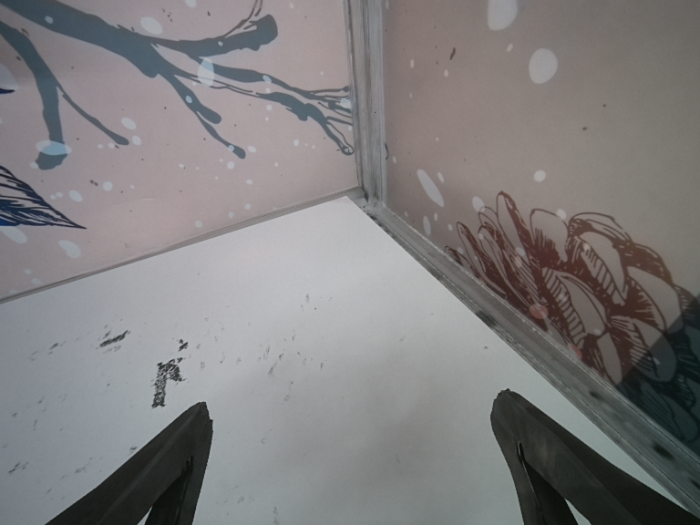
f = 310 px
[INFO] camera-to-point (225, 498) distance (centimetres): 20.1
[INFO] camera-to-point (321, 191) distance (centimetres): 53.7
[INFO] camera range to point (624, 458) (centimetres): 19.7
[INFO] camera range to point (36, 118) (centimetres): 34.5
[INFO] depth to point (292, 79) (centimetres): 42.6
